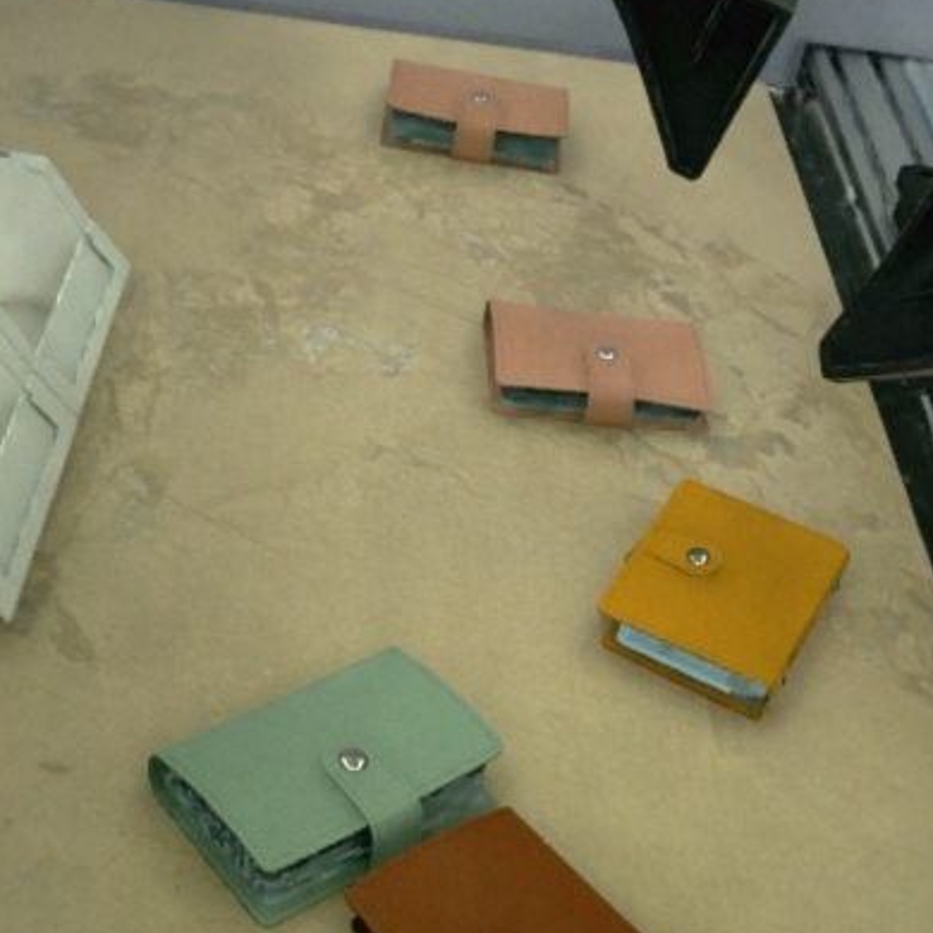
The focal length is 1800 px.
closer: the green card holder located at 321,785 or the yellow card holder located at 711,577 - The green card holder.
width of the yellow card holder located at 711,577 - 8 cm.
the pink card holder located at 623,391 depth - 85 cm.
